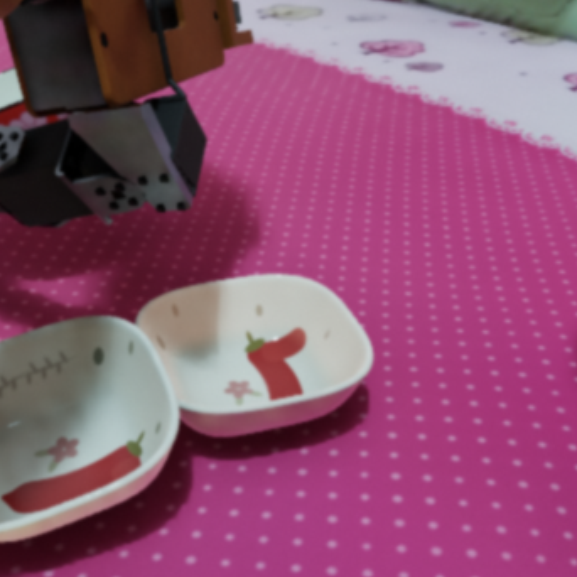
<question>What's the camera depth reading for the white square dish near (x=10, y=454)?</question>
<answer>33.0 centimeters</answer>
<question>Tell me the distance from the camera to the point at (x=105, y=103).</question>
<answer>27.4 centimeters</answer>
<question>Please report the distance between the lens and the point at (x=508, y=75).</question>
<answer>85.7 centimeters</answer>
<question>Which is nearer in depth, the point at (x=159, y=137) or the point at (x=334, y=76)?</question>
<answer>the point at (x=159, y=137)</answer>
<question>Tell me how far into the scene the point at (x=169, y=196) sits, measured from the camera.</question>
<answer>30.5 centimeters</answer>
